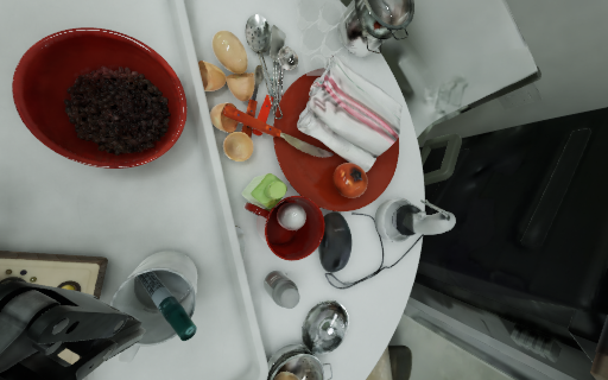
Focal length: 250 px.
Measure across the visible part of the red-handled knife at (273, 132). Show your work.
Real size ≈ 18.8 cm
Opposite edges: (223, 109), (326, 157)
Size in the image = √((326 - 223)² + (157 - 109)²) = 114 px
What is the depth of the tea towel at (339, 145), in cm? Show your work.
Real size ≈ 16.0 cm
Opposite edges: (300, 112), (367, 169)
Size in the image = √((367 - 300)² + (169 - 112)²) = 88 px
Distance = focal length · real size / size in the image = 250 · 16.0 / 88 = 45.5 cm
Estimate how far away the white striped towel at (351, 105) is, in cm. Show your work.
Real size ≈ 16.9 cm
Opposite edges: (317, 79), (396, 139)
Size in the image = √((396 - 317)² + (139 - 79)²) = 99 px
Distance = focal length · real size / size in the image = 250 · 16.9 / 99 = 42.7 cm
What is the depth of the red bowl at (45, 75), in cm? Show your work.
Real size ≈ 16.0 cm
Opposite edges: (78, 162), (121, 33)
Size in the image = √((121 - 78)² + (162 - 33)²) = 136 px
Distance = focal length · real size / size in the image = 250 · 16.0 / 136 = 29.4 cm
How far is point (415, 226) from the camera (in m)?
0.47
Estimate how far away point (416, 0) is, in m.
0.70
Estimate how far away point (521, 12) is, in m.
0.72
